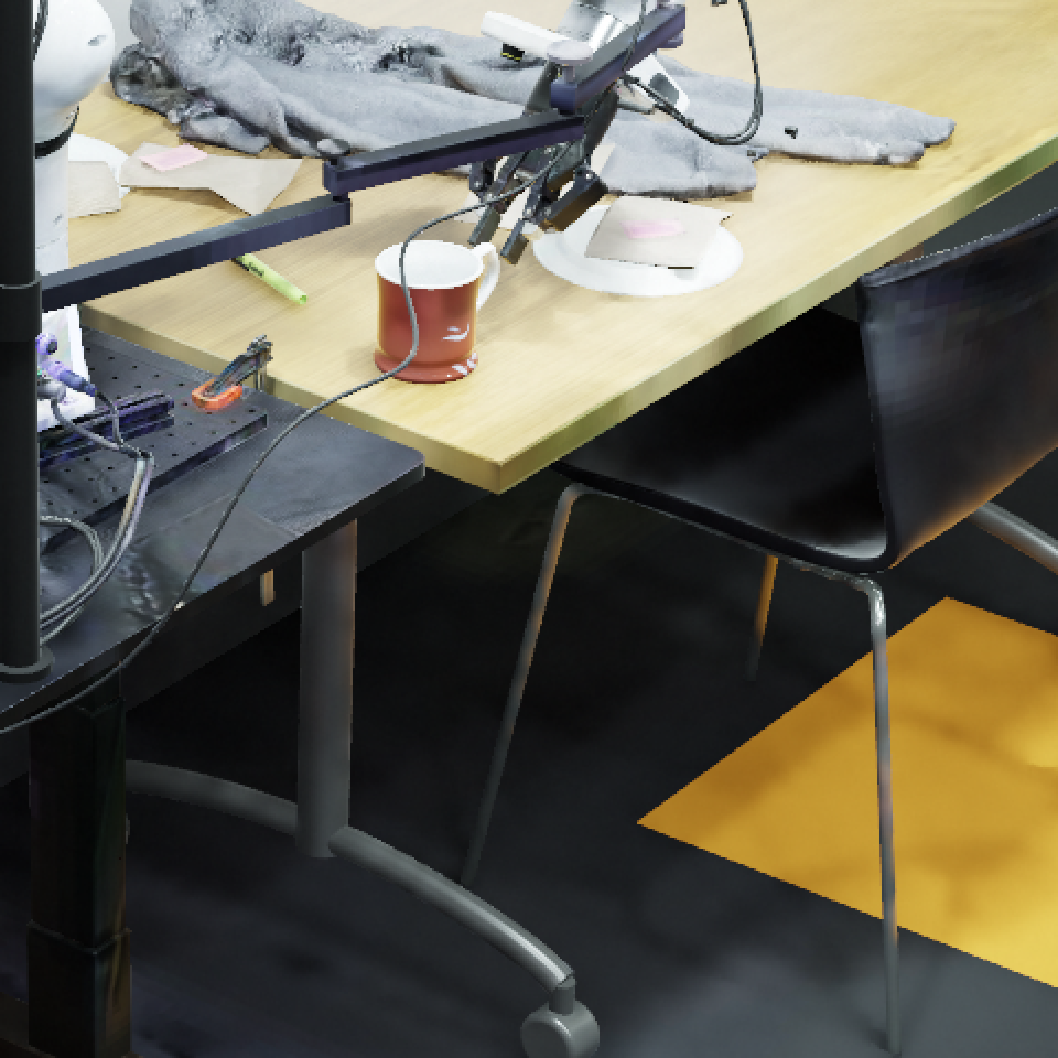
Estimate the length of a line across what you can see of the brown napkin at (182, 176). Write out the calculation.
Real size ≈ 15.6 cm
Endpoints: (119, 169), (285, 188)
Apparent size = √((285 − 119)² + (188 − 169)²) = 167 px
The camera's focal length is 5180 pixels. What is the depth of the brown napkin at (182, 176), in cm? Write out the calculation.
Distance = focal length × real size ÷ apparent size = 5180 × 15.6 ÷ 167 = 483.9 cm
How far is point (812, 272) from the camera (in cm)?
467.3
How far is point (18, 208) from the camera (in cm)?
376.6
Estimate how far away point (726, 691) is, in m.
5.557
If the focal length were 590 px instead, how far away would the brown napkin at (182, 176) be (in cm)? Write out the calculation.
Distance = focal length × real size ÷ apparent size = 590 × 15.6 ÷ 167 = 55.1 cm
